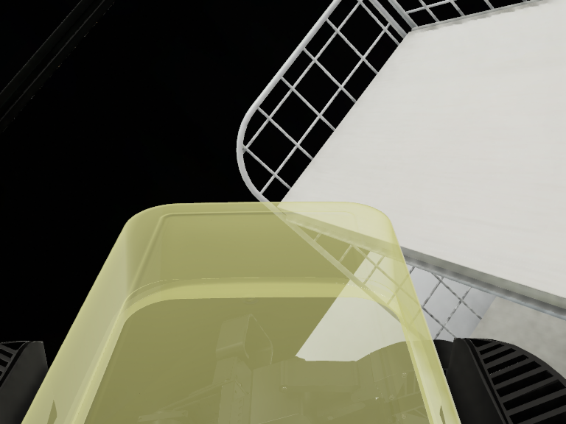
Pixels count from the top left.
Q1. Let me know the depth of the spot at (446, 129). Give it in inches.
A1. 12 inches from the camera.

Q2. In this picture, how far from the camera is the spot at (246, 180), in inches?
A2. Estimated at 16 inches.

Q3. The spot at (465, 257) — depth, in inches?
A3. Looks like 10 inches.

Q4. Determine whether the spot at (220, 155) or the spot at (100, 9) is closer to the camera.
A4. the spot at (100, 9)

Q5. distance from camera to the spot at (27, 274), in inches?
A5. Somewhere near 47 inches.

